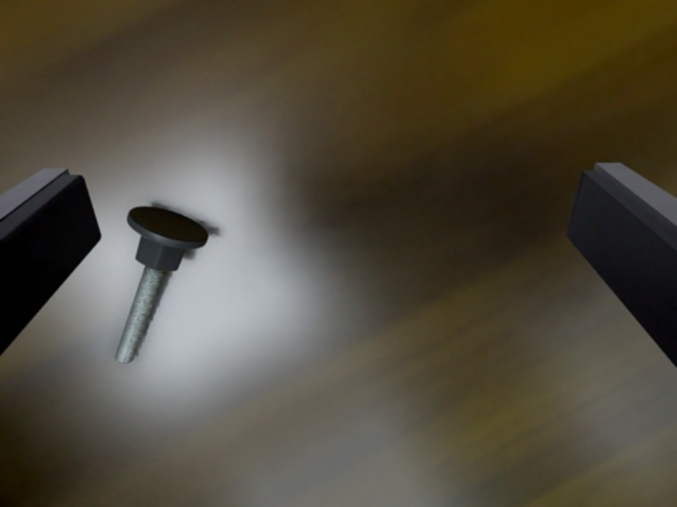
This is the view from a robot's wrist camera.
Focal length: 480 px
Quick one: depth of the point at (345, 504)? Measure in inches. 11.3in from the camera.
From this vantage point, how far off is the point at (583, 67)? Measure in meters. That's 0.270m.
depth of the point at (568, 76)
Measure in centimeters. 27.0cm or so.
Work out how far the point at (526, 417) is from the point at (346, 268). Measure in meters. Estimated: 0.144m.
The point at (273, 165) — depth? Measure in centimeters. 26.2cm from the camera.
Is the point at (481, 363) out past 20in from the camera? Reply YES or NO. NO.
